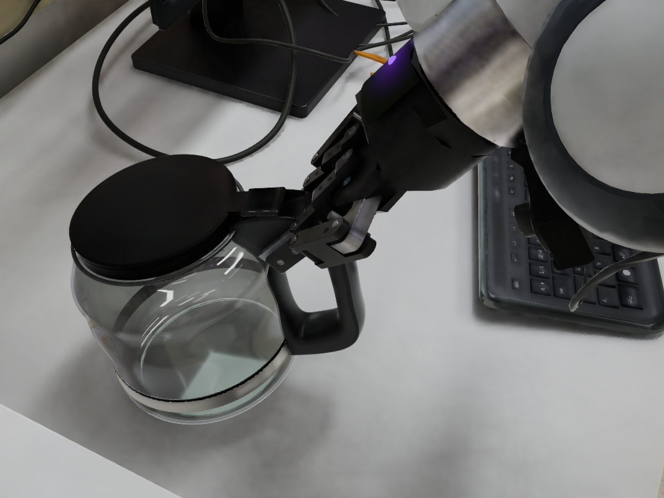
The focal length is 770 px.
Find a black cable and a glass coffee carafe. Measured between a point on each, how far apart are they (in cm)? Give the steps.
Black cable: at (29, 14), depth ≈ 82.8 cm
Glass coffee carafe: at (216, 309), depth ≈ 49.3 cm
Gap across the image ≈ 37.1 cm
Depth gap = 82.8 - 49.3 = 33.5 cm
Distance = sqrt(gap across the image^2 + depth gap^2) = sqrt(37.1^2 + 33.5^2) = 50.0 cm
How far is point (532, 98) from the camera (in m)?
0.261
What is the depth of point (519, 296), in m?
0.641
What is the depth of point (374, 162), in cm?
42.4
